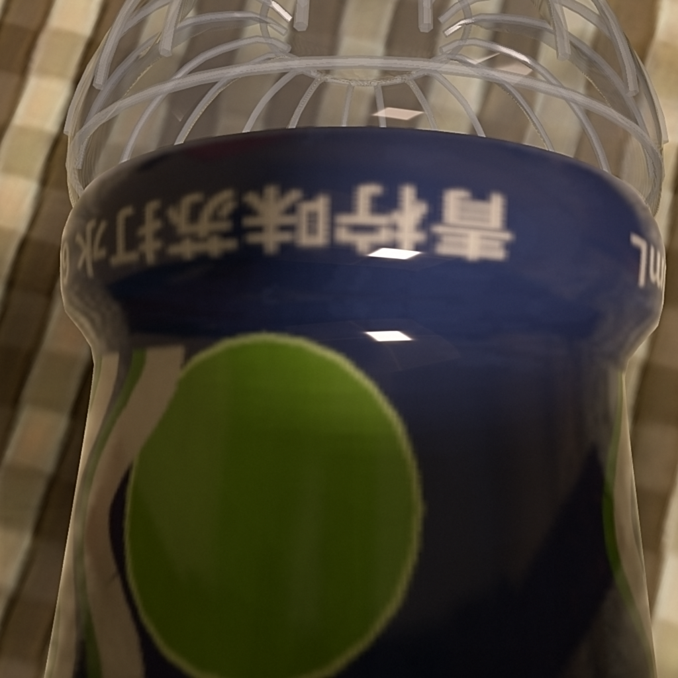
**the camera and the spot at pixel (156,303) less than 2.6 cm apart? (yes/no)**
No.

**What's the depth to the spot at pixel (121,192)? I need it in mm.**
57 mm.

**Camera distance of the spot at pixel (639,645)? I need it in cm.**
5.9 cm.

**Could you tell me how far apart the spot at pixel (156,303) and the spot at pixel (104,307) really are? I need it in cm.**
0.8 cm.

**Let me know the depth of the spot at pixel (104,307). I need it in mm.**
61 mm.

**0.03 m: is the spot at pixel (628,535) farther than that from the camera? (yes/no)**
Yes.

